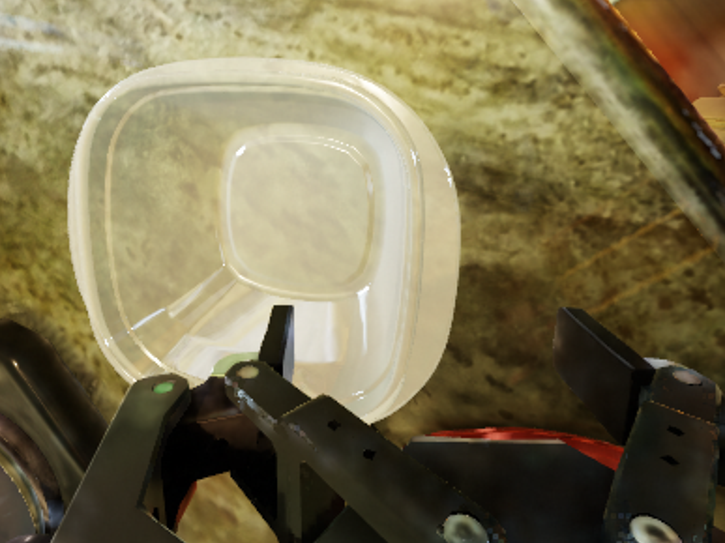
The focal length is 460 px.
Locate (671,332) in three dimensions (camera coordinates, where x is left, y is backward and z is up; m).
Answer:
(-0.149, -0.254, -0.026)

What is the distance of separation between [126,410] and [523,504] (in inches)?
2.96

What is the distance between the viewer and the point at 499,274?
0.846ft

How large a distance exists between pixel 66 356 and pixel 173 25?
0.258m

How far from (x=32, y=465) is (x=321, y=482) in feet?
1.074

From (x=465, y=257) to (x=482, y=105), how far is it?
8.0 cm

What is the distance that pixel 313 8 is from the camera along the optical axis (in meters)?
0.223

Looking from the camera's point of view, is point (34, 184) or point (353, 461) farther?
point (34, 184)

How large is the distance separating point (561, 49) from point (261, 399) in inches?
8.21

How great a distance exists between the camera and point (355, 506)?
7.8 cm

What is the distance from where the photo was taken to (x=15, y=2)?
0.809 ft

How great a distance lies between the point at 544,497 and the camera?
0.283ft

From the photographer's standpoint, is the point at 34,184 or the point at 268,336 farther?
the point at 34,184

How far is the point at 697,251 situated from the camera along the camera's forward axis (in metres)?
0.238

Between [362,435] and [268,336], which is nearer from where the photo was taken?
[362,435]

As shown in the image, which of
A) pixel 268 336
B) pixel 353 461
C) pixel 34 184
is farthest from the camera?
pixel 34 184

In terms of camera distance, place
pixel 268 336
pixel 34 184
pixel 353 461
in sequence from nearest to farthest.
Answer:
pixel 353 461 < pixel 268 336 < pixel 34 184

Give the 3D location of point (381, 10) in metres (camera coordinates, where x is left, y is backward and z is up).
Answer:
(-0.009, -0.219, 0.134)

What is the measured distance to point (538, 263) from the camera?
9.94 inches

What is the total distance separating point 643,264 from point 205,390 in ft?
0.724

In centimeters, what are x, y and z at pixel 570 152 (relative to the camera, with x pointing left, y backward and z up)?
(-9.9, -23.0, 6.0)

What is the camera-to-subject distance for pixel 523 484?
0.290 ft

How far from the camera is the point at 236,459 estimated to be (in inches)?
4.31
